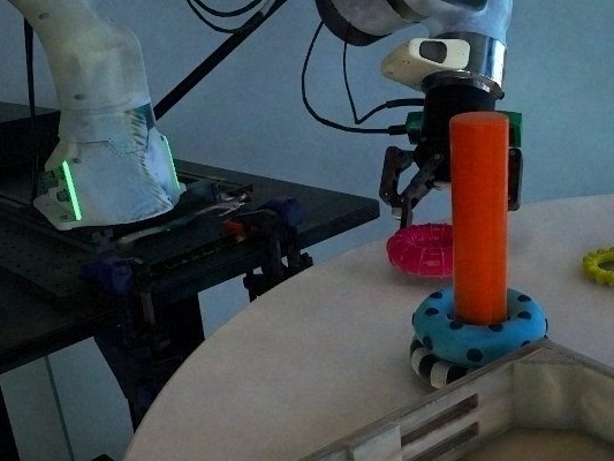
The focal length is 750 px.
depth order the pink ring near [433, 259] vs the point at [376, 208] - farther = point at [376, 208]
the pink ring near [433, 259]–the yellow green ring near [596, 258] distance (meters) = 0.159
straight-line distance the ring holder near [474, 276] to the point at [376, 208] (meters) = 0.521
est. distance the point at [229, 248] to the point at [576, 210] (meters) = 0.416
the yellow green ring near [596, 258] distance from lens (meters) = 0.707
